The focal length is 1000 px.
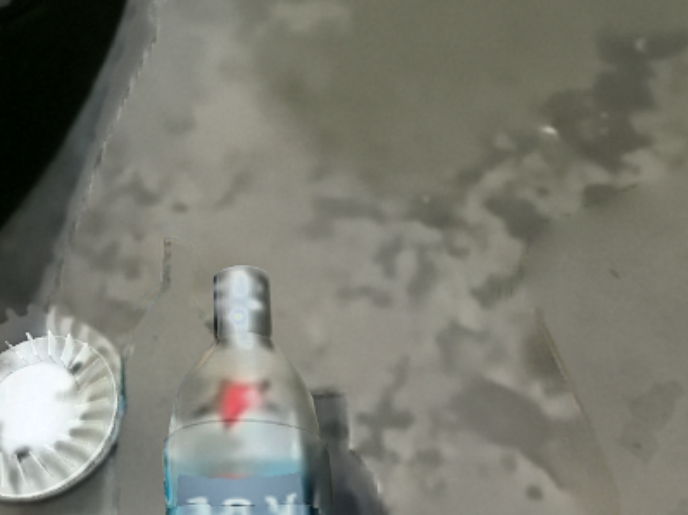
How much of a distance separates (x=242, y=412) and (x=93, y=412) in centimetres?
30.1

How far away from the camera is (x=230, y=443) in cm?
37.3

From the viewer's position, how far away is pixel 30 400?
0.642 metres

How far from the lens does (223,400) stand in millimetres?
384

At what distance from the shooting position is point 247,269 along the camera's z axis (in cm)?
43.3

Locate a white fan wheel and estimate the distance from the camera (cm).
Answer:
(30, 414), 63.7 cm

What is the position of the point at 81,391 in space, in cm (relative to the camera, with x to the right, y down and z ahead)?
(-17.2, 8.9, 64.5)

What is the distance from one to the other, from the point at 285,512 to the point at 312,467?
0.94 inches

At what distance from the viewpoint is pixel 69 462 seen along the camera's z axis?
623 millimetres

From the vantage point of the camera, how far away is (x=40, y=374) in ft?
2.137

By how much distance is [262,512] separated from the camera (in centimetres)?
36.3

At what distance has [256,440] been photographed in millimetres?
374

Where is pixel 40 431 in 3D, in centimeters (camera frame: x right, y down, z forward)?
(-19.5, 11.3, 63.1)
